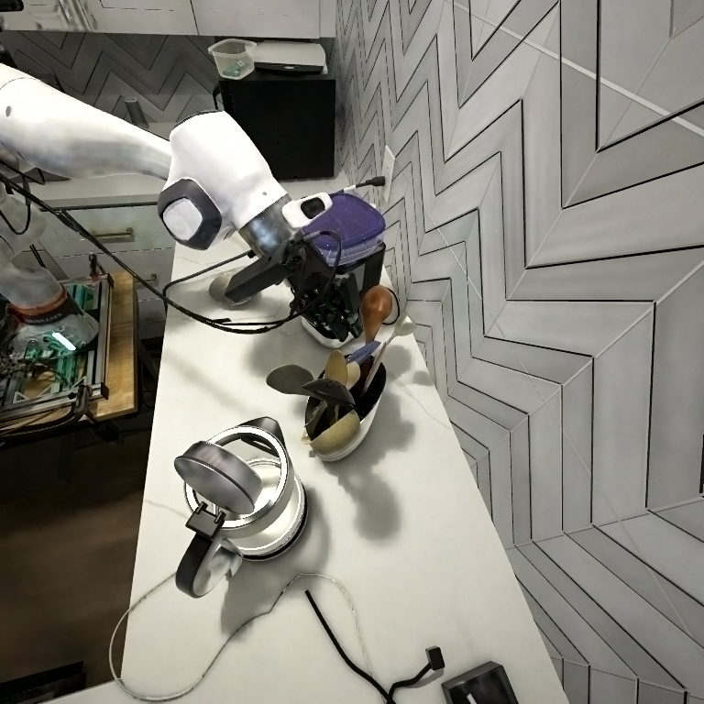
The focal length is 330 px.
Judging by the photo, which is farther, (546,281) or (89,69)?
(89,69)

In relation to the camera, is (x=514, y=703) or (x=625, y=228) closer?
(x=625, y=228)

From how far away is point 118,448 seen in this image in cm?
156.7

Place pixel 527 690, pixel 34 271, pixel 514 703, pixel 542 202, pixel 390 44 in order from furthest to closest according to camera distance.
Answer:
1. pixel 34 271
2. pixel 390 44
3. pixel 527 690
4. pixel 514 703
5. pixel 542 202

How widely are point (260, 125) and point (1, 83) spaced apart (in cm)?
84.4

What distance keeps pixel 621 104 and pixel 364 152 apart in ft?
3.015

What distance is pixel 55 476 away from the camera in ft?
4.131

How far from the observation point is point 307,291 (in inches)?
20.07

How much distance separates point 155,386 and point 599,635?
139.5cm

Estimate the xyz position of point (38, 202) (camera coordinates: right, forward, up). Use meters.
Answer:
(-0.460, 0.487, 0.219)

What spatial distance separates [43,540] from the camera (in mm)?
1337

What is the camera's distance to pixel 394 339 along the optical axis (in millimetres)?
884

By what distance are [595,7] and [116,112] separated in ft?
6.278

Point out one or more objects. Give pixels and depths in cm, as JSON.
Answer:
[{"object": "wooden spoon", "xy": [374, 302], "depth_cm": 64.8}, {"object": "white black slab", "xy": [306, 61], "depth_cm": 111.3}]

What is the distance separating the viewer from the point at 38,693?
92.9 cm

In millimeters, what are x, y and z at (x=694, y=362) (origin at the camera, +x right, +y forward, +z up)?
(288, 280, -9)

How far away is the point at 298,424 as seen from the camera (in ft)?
2.381

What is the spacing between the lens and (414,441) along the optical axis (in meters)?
0.720
